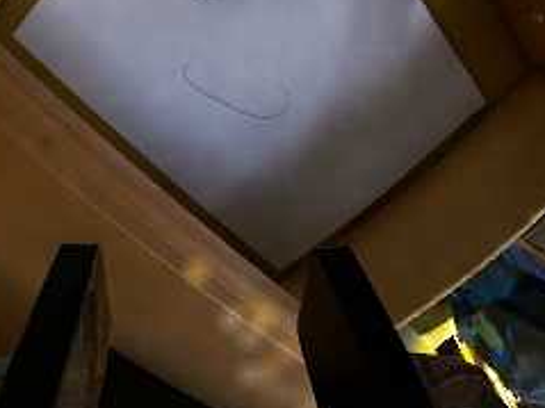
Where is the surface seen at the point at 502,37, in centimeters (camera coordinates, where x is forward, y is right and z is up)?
(28.4, 18.1, 11.6)

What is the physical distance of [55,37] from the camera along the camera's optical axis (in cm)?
24.6

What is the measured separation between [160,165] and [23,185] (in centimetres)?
17.0

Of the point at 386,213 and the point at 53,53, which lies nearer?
the point at 53,53

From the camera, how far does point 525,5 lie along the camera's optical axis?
236 mm

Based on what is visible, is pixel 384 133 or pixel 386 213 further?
pixel 386 213

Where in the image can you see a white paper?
[327, 115]

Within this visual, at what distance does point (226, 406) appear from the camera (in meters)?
0.216

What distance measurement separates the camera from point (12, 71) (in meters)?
0.122

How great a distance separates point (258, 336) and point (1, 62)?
150 millimetres

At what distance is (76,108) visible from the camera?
10.82 inches

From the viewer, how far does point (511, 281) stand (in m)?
0.435

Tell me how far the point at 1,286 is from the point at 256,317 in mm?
111

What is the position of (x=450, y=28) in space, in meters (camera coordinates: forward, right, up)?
(0.277, 0.132, 0.118)

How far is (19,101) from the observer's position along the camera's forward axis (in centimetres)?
12.1

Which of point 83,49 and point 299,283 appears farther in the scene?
point 299,283

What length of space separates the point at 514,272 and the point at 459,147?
0.213 metres

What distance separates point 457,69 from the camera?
0.291m
